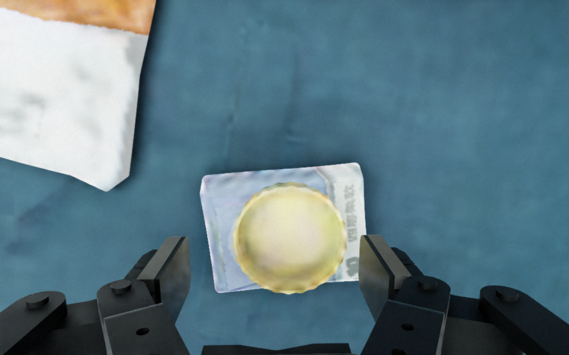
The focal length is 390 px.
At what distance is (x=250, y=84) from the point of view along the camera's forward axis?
18.3 centimetres

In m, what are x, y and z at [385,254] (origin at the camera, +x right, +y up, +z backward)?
(0.033, -0.025, -0.128)

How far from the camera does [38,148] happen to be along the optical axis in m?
0.17

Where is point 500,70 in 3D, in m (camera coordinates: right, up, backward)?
(0.101, 0.050, -0.185)

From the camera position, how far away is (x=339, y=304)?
8.19 inches

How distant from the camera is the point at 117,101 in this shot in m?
0.17

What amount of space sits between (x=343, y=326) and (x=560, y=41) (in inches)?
6.86

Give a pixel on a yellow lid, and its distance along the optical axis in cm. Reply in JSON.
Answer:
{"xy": [299, 231], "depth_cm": 17.3}

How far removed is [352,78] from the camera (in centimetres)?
18.4

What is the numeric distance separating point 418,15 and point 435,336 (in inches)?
5.89

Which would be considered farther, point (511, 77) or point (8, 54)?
point (511, 77)

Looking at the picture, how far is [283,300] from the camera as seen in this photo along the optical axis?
0.21 m

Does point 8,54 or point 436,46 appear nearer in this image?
point 8,54

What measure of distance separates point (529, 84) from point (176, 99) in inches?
6.54

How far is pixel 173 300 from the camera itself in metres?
0.13

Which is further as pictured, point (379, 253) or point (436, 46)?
point (436, 46)

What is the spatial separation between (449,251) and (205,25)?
163 millimetres

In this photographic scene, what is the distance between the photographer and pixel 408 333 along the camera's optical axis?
3.01 inches
